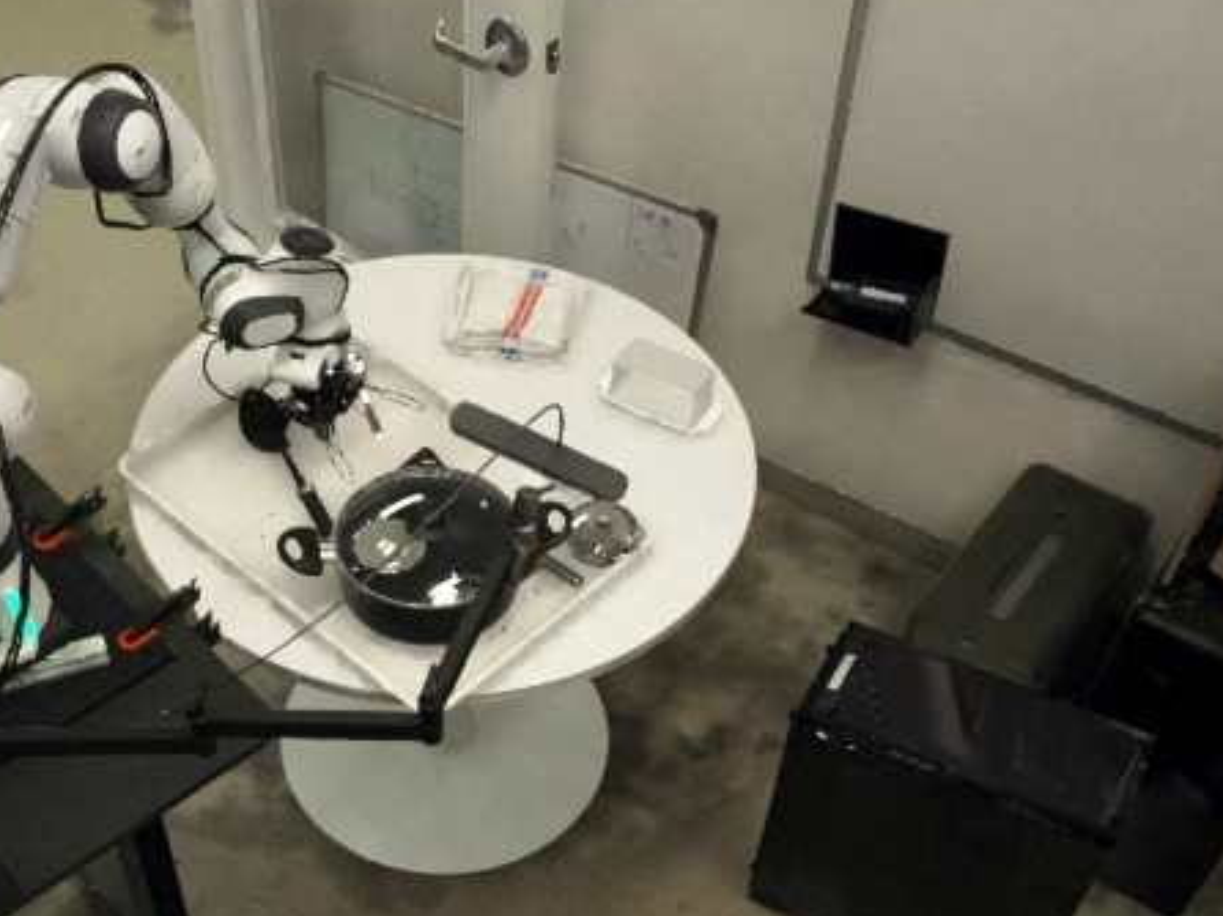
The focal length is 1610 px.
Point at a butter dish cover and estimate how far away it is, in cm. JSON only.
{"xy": [681, 396], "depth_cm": 229.7}
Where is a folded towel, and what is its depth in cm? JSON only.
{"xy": [516, 319], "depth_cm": 246.1}
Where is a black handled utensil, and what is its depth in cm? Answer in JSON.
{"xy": [264, 418], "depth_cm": 236.5}
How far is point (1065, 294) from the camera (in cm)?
255.1
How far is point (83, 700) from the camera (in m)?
1.835
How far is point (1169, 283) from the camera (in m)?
2.430
